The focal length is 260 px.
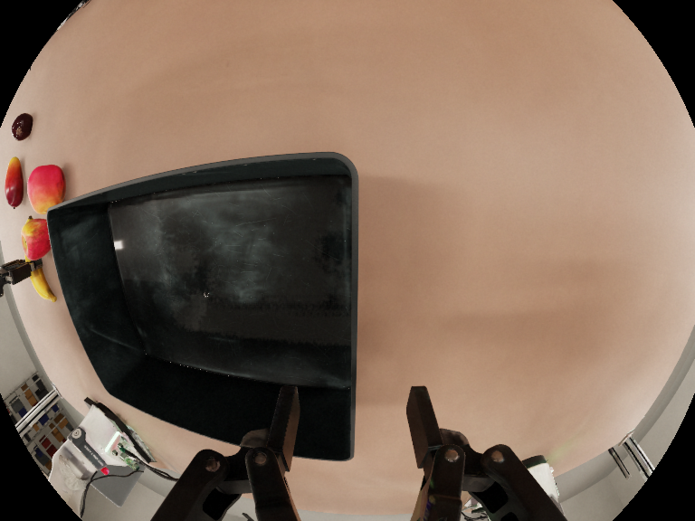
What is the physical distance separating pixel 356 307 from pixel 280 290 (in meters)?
0.123

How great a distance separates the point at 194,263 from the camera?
0.231 meters

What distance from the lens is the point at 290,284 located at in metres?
0.231

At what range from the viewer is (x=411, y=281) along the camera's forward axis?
227mm

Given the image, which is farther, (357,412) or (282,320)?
(357,412)

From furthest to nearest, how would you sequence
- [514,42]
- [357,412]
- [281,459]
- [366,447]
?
1. [366,447]
2. [357,412]
3. [514,42]
4. [281,459]

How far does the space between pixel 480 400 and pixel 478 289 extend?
0.549 feet

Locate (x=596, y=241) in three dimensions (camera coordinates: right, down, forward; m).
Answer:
(0.293, -0.022, 0.199)

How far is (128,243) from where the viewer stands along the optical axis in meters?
0.231

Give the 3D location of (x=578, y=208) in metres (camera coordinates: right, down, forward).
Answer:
(0.248, -0.056, 0.192)

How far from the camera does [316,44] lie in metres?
0.169

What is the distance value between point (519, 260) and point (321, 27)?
11.44 inches

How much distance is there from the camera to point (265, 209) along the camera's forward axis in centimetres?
21.1

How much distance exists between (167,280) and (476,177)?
1.091ft

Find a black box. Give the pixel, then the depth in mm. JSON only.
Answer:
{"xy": [172, 258], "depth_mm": 232}

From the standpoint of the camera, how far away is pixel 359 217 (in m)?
0.213

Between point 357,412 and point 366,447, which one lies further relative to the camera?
point 366,447

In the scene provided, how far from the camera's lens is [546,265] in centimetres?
21.3
